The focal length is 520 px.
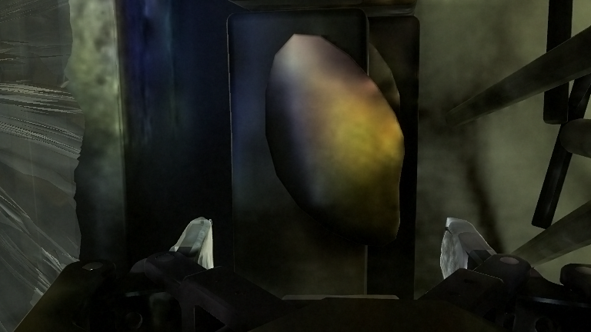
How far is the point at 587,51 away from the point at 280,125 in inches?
3.98

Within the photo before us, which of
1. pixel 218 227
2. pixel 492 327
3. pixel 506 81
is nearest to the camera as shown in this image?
pixel 492 327

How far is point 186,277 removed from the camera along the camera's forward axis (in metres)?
0.130

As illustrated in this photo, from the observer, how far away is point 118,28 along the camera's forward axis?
6.48 inches

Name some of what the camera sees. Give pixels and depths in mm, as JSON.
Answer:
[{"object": "small black tripod", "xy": [570, 51], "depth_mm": 121}]

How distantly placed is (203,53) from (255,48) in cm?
5.2

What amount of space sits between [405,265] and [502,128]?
0.121 m

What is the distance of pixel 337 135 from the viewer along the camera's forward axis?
0.184 meters

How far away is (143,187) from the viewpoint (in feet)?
0.600

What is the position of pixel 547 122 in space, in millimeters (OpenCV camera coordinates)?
(88, -15, 183)

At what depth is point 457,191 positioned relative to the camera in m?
0.309

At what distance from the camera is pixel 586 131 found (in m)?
0.149

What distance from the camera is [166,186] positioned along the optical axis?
201mm

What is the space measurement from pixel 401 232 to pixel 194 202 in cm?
9.0

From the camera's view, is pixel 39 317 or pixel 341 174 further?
pixel 341 174

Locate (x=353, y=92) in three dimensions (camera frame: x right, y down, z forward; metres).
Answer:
(0.020, -0.025, 0.180)

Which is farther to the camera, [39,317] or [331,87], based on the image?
[331,87]

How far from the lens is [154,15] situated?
0.188 metres
